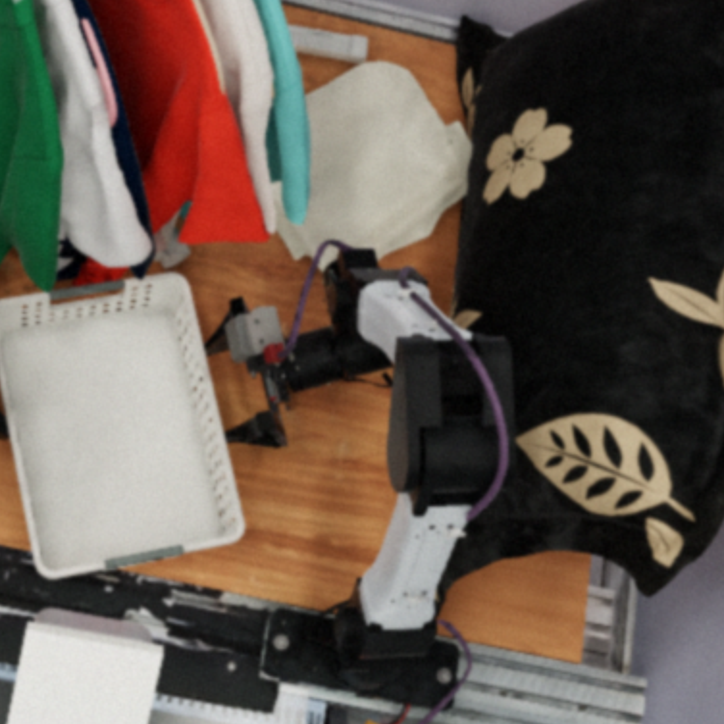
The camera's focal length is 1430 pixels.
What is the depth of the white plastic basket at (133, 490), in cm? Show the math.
Physical size: about 29.4 cm
Opposite edges: (89, 285), (143, 562)
Size in the image = sqrt((143 - 89)^2 + (562 - 285)^2) = 282 px
Depth = focal length * physical size / size in the image = 1430 * 29.4 / 282 = 149.1 cm
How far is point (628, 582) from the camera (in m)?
1.61
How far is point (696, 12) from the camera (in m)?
1.42
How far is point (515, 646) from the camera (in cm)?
151.7
